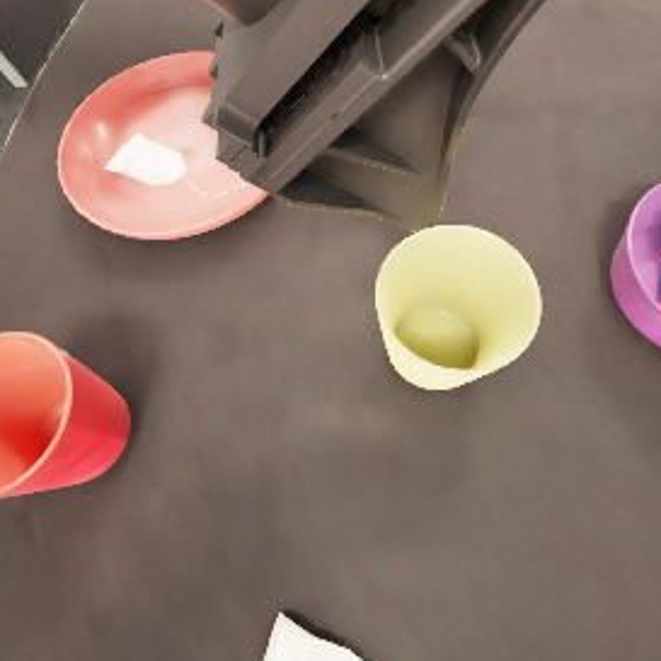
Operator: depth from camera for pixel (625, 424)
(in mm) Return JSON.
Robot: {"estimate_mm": 276}
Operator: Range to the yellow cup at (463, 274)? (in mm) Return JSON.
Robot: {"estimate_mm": 261}
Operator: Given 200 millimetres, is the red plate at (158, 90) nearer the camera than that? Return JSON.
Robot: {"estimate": false}
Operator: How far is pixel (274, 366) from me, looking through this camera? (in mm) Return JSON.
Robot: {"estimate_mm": 300}
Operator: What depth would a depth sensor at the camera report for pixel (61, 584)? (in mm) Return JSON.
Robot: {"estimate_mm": 269}
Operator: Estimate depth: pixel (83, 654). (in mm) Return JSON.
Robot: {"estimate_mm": 258}
